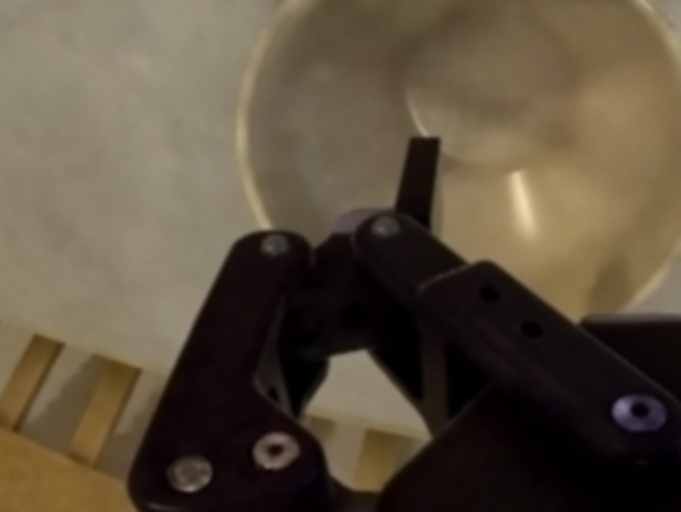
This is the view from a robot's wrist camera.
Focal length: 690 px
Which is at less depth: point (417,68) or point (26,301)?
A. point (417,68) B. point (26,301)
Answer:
A
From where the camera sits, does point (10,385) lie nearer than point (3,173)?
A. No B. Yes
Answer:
A
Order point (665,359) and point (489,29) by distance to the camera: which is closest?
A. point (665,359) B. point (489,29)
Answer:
A
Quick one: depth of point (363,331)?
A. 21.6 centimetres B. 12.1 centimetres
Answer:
B
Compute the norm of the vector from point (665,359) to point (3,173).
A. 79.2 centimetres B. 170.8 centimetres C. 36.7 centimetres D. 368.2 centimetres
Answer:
C
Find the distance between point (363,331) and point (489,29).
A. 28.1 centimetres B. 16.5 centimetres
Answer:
B
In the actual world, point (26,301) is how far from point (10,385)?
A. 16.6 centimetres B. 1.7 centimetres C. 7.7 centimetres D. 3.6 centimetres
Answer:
C
